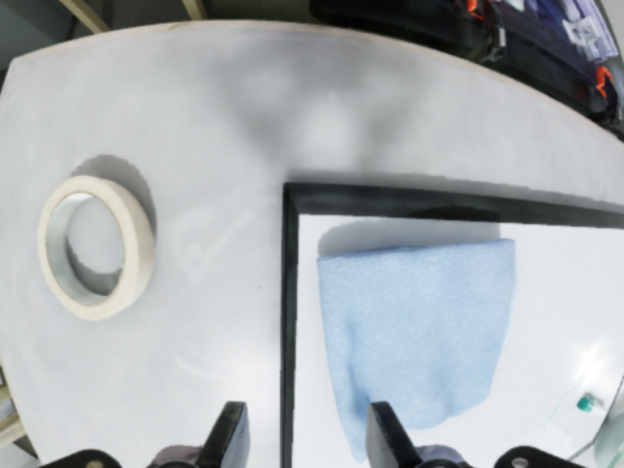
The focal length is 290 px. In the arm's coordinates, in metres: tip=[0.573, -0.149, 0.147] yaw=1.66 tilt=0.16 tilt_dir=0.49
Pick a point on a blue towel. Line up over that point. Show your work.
Blue towel: at (426, 333)
Where the gripper would land: (297, 325)
Error right in the image ~ 0.083 m
Error up in the image ~ -0.004 m
Image right, in the arm's axes = (cos(yaw), sin(yaw)) = (cos(1.66), sin(1.66)) = (-0.089, 0.996)
Image up, in the arm's axes = (-sin(yaw), cos(yaw)) = (-0.996, -0.089)
Move = error right * image right + error up * image up = 0.083 * (-0.089, 0.996) + (-0.004) * (-0.996, -0.089) = (-0.003, 0.083) m
Target = tip + move = (0.573, -0.149) + (-0.003, 0.083) = (0.570, -0.066) m
Length of the move = sqrt((-0.003)**2 + 0.083**2) = 0.083 m
Lined up before moving (within 0.02 m)? 0.083 >= 0.02, so no
